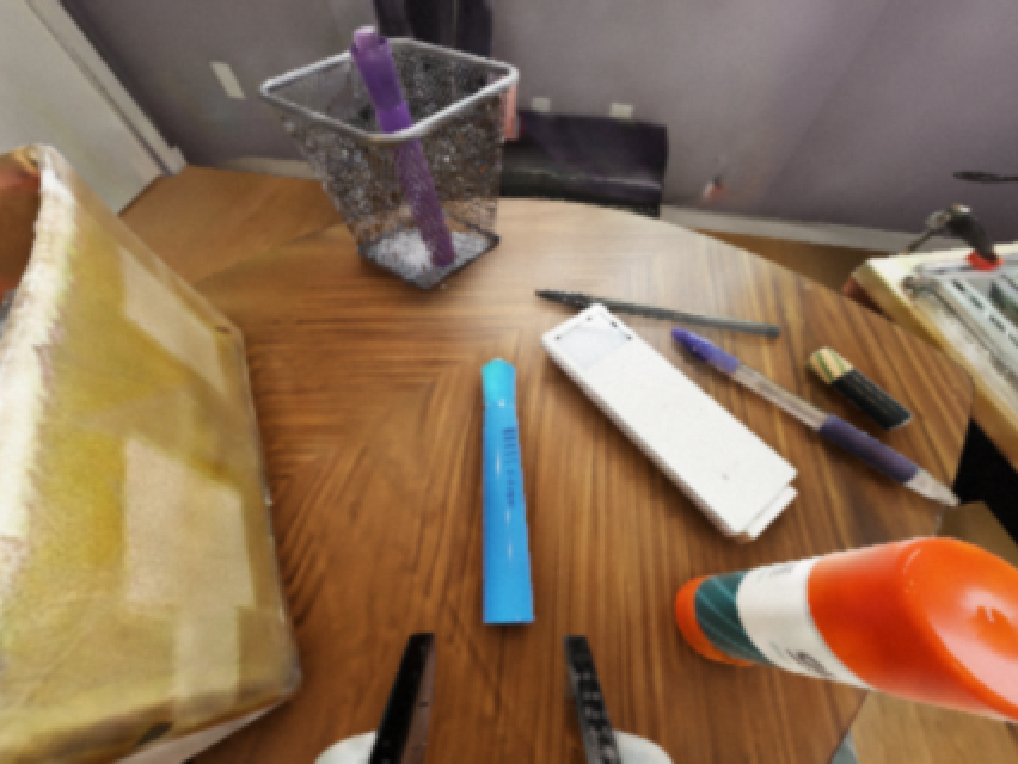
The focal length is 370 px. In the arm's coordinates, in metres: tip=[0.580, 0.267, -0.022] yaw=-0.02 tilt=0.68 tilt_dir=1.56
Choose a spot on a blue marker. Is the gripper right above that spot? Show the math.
Blue marker: at (500, 562)
Where the gripper would land: (502, 649)
Gap right in the picture ~ 0.000 m
Gap up in the picture ~ 0.029 m
Picture right, in the arm's axes = (cos(yaw), sin(yaw)) = (cos(-0.02), sin(-0.02)) = (1.000, -0.020)
Picture up, in the arm's axes = (-sin(yaw), cos(yaw)) = (0.020, 1.000)
Move = gap right * picture right + gap up * picture up = 0.000 * (1.000, -0.020) + 0.029 * (0.020, 1.000) = (0.001, 0.029) m
Target = tip + move = (0.580, 0.267) + (0.001, 0.029) = (0.581, 0.296) m
Length of the move = sqrt(0.001**2 + 0.029**2) = 0.029 m
Lined up (within 0.02 m)? 0.029 >= 0.02, so no
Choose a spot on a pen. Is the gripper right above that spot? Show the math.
Pen: at (842, 430)
Where the gripper would land: (502, 649)
Gap right in the picture ~ 0.165 m
Gap up in the picture ~ 0.086 m
Picture right, in the arm's axes = (cos(yaw), sin(yaw)) = (cos(-0.02), sin(-0.02)) = (1.000, -0.020)
Picture up, in the arm's axes = (-sin(yaw), cos(yaw)) = (0.020, 1.000)
Move = gap right * picture right + gap up * picture up = 0.165 * (1.000, -0.020) + 0.086 * (0.020, 1.000) = (0.167, 0.083) m
Target = tip + move = (0.580, 0.267) + (0.167, 0.083) = (0.747, 0.350) m
Length of the move = sqrt(0.167**2 + 0.083**2) = 0.186 m
Lined up (within 0.02 m)? 0.186 >= 0.02, so no
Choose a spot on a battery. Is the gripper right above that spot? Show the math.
Battery: at (885, 414)
Where the gripper would land: (502, 649)
Gap right in the picture ~ 0.189 m
Gap up in the picture ~ 0.095 m
Picture right, in the arm's axes = (cos(yaw), sin(yaw)) = (cos(-0.02), sin(-0.02)) = (1.000, -0.020)
Picture up, in the arm's axes = (-sin(yaw), cos(yaw)) = (0.020, 1.000)
Move = gap right * picture right + gap up * picture up = 0.189 * (1.000, -0.020) + 0.095 * (0.020, 1.000) = (0.191, 0.091) m
Target = tip + move = (0.580, 0.267) + (0.191, 0.091) = (0.771, 0.358) m
Length of the move = sqrt(0.191**2 + 0.091**2) = 0.212 m
Lined up (within 0.02 m)? 0.212 >= 0.02, so no
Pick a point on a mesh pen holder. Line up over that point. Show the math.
Mesh pen holder: at (383, 251)
Where the gripper would land: (502, 649)
Gap right in the picture ~ -0.086 m
Gap up in the picture ~ 0.231 m
Picture right, in the arm's axes = (cos(yaw), sin(yaw)) = (cos(-0.02), sin(-0.02)) = (1.000, -0.020)
Picture up, in the arm's axes = (-sin(yaw), cos(yaw)) = (0.020, 1.000)
Move = gap right * picture right + gap up * picture up = -0.086 * (1.000, -0.020) + 0.231 * (0.020, 1.000) = (-0.081, 0.233) m
Target = tip + move = (0.580, 0.267) + (-0.081, 0.233) = (0.499, 0.500) m
Length of the move = sqrt((-0.081)**2 + 0.233**2) = 0.247 m
Lined up before moving (within 0.02 m)? 0.247 >= 0.02, so no
